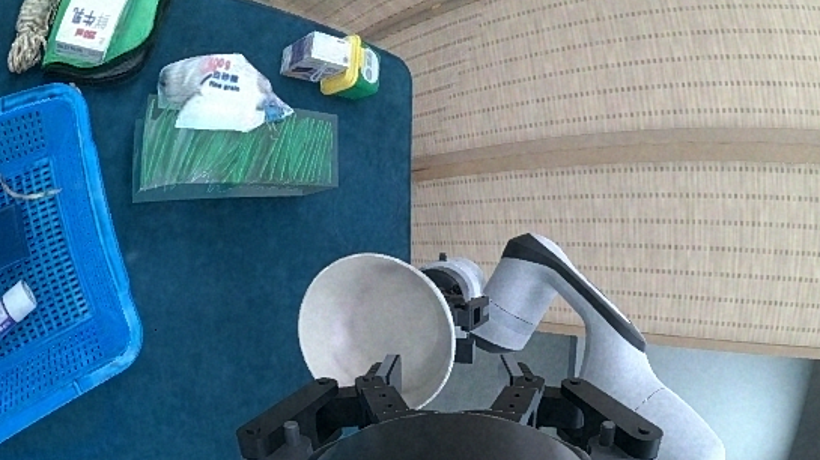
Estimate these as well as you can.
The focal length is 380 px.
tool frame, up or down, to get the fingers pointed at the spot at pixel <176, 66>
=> up
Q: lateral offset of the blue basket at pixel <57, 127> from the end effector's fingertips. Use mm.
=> left 372 mm
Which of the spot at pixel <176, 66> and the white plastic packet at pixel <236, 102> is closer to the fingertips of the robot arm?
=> the white plastic packet
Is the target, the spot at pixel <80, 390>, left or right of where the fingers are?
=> left
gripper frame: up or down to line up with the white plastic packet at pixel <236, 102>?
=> up
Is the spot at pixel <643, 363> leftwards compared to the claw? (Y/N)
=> N
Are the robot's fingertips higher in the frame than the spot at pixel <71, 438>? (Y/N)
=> Y
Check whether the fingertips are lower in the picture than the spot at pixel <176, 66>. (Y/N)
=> Y
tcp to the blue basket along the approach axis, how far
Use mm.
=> ~28 mm
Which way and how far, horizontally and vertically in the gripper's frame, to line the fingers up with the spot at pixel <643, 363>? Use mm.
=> right 211 mm and down 60 mm
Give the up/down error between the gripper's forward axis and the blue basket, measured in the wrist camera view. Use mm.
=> up 192 mm
